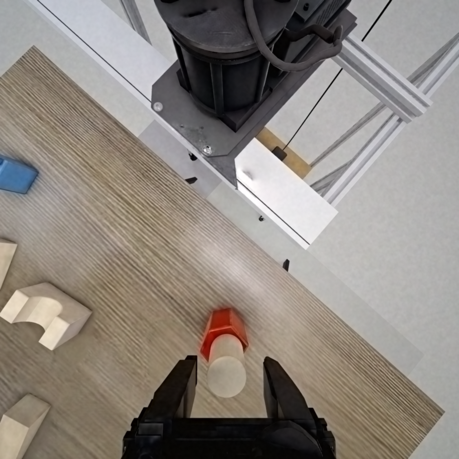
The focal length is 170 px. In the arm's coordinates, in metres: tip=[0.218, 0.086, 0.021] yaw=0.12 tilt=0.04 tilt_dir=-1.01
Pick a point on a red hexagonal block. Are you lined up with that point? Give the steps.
Red hexagonal block: at (226, 316)
Where the gripper would land: (229, 351)
Gap right in the picture ≈ -0.002 m
Gap up in the picture ≈ 0.022 m
Picture right, in the arm's axes = (cos(yaw), sin(yaw)) = (cos(0.12), sin(0.12)) = (0.993, 0.120)
Picture up, in the arm's axes = (-sin(yaw), cos(yaw)) = (-0.120, 0.993)
Move = gap right × picture right + gap up × picture up = -0.002 × (0.993, 0.120) + 0.022 × (-0.120, 0.993) = (-0.005, 0.022) m
Goal = tip + move = (0.218, 0.086) + (-0.005, 0.022) = (0.213, 0.108) m
Length of the move = √((-0.005)² + 0.022²) = 0.023 m
Lined up (within 0.02 m)? 0.023 ≥ 0.02, so no
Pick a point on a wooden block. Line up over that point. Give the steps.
Wooden block: at (66, 315)
Where the gripper would land: (229, 351)
Gap right in the picture ≈ -0.160 m
Gap up in the picture ≈ 0.024 m
Picture right, in the arm's axes = (cos(yaw), sin(yaw)) = (cos(0.12), sin(0.12)) = (0.993, 0.120)
Picture up, in the arm's axes = (-sin(yaw), cos(yaw)) = (-0.120, 0.993)
Move = gap right × picture right + gap up × picture up = -0.160 × (0.993, 0.120) + 0.024 × (-0.120, 0.993) = (-0.162, 0.005) m
Goal = tip + move = (0.218, 0.086) + (-0.162, 0.005) = (0.056, 0.091) m
Length of the move = √((-0.162)² + 0.005²) = 0.162 m
Lined up to begin with (within 0.02 m)? 0.162 ≥ 0.02, so no
